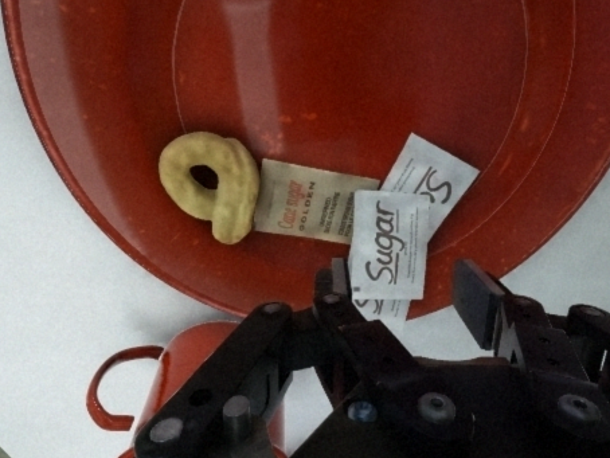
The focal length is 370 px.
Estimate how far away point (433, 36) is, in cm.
16.3
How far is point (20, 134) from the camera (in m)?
0.169
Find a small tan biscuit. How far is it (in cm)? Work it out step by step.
Location: (237, 175)
Opposite edges: (174, 139), (252, 217)
Size in the image = √((252 − 174)² + (217 − 139)²) = 110 px
Actual size ≈ 4.8 cm
Depth = focal length × actual size / size in the image = 370 × 4.8 / 110 = 16.1 cm
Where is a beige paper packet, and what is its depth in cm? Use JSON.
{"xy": [311, 198], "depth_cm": 19.5}
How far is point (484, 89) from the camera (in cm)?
17.8
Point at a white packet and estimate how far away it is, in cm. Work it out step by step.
Location: (378, 269)
Opposite edges: (387, 299), (392, 192)
Size in the image = √((392 − 387)² + (299 − 192)²) = 107 px
Actual size ≈ 6.2 cm
Depth = focal length × actual size / size in the image = 370 × 6.2 / 107 = 21.4 cm
